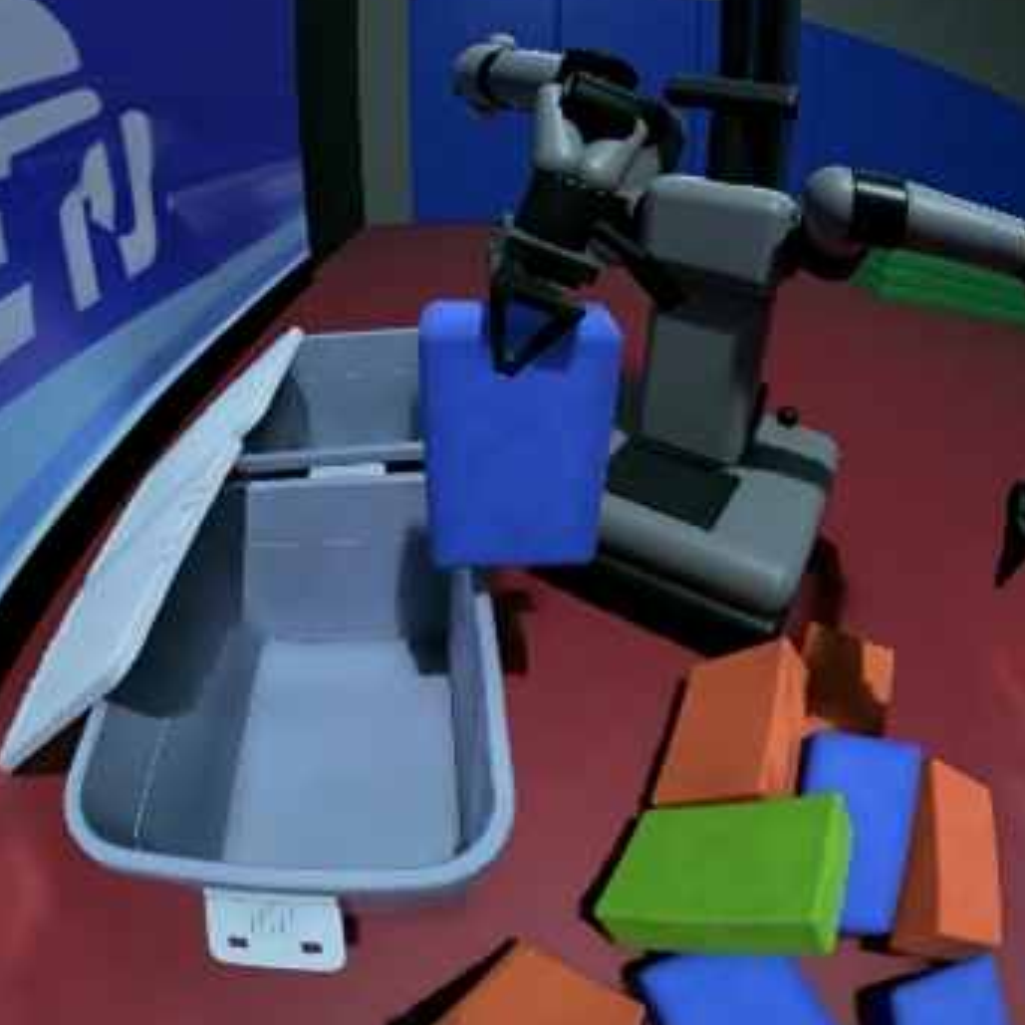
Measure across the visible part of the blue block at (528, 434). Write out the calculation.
Actual size ≈ 14.7 cm
Opposite edges: (422, 434), (612, 434)
Size in the image = 612 - 422 = 190 px
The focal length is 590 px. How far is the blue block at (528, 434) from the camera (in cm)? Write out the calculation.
Distance = focal length × actual size / size in the image = 590 × 14.7 / 190 = 45.6 cm
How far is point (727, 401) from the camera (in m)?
0.789
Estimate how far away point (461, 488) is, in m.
0.468
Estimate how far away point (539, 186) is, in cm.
35.9
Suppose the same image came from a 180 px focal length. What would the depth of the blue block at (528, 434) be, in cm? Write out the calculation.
Distance = focal length × actual size / size in the image = 180 × 14.7 / 190 = 13.9 cm
